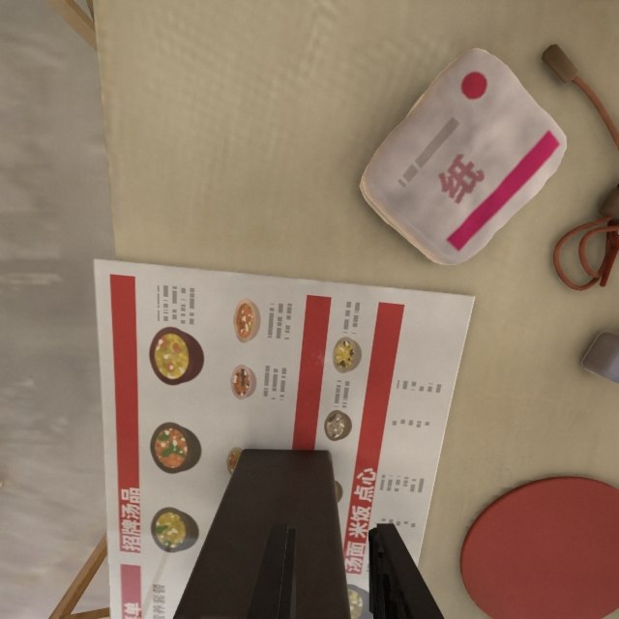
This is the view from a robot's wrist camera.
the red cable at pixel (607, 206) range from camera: 8.6 inches
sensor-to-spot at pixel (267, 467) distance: 9.7 inches
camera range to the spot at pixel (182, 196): 9.2 inches
